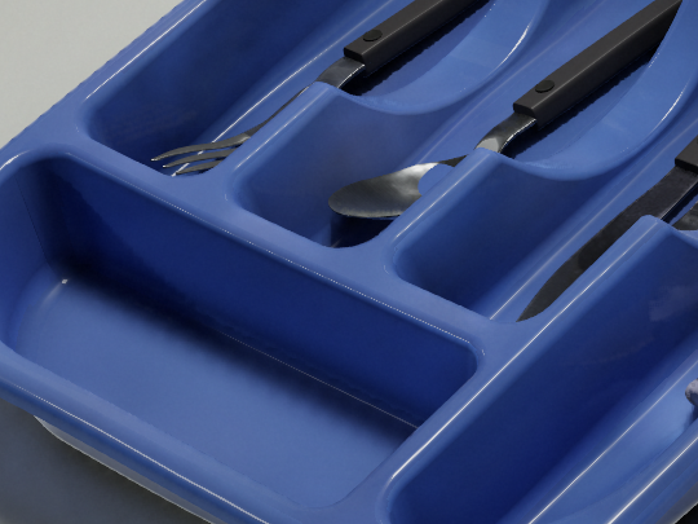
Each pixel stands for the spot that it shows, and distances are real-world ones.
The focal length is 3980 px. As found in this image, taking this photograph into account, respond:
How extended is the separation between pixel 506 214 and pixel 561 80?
0.08 m

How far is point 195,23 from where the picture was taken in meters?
1.31

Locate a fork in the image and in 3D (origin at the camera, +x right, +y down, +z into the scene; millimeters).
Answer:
(362, 53), at (5, -69, 1327)

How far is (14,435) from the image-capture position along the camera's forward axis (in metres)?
1.25

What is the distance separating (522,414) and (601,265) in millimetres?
53

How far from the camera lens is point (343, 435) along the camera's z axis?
47.73 inches

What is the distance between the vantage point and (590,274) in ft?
3.86

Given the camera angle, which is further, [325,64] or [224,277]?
[325,64]

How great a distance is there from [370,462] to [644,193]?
0.13m

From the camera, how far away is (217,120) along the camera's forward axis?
1.33m

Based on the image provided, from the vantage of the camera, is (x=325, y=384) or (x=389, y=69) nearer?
(x=325, y=384)

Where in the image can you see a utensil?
[600,53]

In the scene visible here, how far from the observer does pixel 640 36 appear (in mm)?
1308

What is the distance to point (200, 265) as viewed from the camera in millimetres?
1247

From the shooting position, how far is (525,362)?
1.16 meters

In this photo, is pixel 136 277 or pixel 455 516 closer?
pixel 455 516

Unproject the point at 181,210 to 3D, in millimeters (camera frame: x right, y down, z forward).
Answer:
(-52, -16, 1240)

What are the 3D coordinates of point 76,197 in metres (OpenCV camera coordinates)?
(-0.087, -0.021, 1.278)

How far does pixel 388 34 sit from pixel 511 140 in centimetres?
7.2
